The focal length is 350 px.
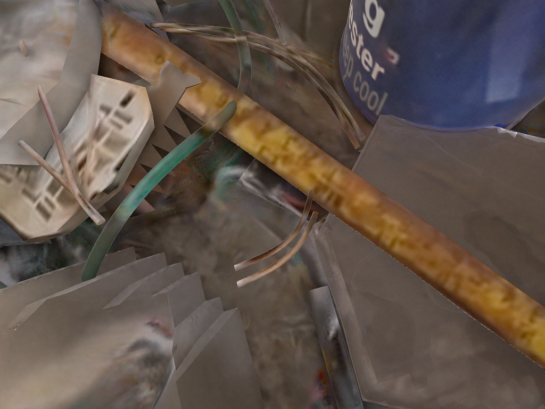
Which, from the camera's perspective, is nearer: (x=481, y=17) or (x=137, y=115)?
(x=481, y=17)

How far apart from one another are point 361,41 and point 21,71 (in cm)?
11.1

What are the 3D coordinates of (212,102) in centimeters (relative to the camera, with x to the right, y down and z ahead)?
(-2.3, -3.9, 13.2)

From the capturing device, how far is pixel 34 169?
12.1cm

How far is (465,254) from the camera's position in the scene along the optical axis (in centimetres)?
11.9

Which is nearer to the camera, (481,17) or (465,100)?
(481,17)

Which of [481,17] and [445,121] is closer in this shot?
[481,17]

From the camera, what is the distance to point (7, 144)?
106 millimetres

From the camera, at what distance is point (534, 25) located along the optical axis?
80 mm

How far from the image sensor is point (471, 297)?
117mm

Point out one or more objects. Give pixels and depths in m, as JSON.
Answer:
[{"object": "long yellow rusty strip", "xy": [439, 270], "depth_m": 0.119}, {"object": "long dark bar", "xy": [336, 362], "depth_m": 0.125}]

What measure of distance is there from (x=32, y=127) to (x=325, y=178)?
0.098 m

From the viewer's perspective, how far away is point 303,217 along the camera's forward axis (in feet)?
0.355

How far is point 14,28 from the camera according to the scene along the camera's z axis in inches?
4.52

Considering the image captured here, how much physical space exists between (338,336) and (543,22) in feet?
0.354

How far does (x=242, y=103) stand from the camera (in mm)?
131

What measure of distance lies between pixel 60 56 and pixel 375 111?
0.116 metres

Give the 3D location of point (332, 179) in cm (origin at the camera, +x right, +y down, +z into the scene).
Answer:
(2.2, -0.9, 12.6)
